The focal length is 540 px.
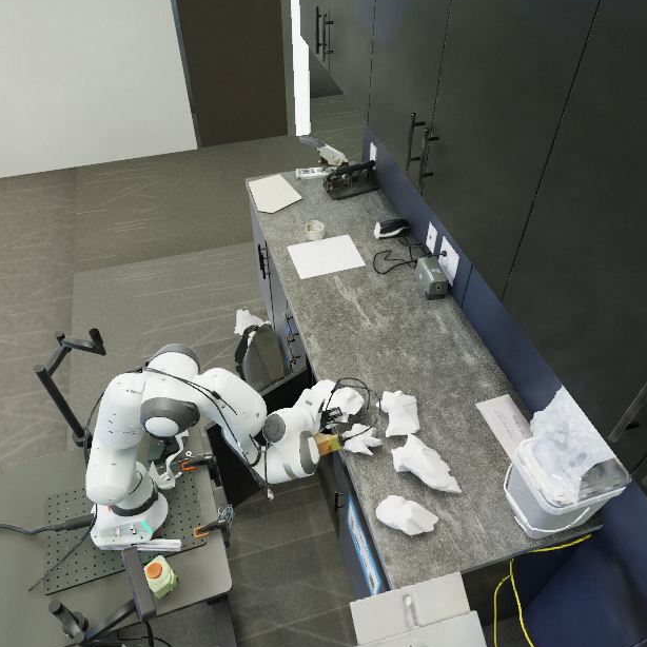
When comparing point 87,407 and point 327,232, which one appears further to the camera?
point 87,407

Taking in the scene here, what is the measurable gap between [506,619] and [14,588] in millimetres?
1753

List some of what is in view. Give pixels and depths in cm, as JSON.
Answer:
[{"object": "clear bucket", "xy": [531, 516], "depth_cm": 143.3}, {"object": "white crumpled paper", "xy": [422, 465], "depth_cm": 156.6}, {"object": "white paper sheet", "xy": [311, 259], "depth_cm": 230.8}]

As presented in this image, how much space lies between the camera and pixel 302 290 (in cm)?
218.0

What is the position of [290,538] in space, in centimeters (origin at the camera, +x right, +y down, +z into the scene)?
(-14.4, 93.5, 235.4)

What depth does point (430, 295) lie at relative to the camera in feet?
6.945

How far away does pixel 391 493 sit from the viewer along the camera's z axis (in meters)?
1.581

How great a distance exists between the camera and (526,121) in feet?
3.198

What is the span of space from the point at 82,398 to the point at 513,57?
2.638m

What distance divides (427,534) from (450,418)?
0.398 metres

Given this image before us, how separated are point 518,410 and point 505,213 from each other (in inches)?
34.97

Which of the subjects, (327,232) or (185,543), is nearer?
(185,543)

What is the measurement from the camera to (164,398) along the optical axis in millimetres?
1105

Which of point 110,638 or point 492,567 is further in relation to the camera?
point 110,638

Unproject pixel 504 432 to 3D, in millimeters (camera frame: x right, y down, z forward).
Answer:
(571, 344, 1720)

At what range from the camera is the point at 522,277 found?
109.1cm

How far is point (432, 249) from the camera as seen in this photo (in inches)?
88.11

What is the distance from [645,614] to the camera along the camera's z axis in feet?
4.706
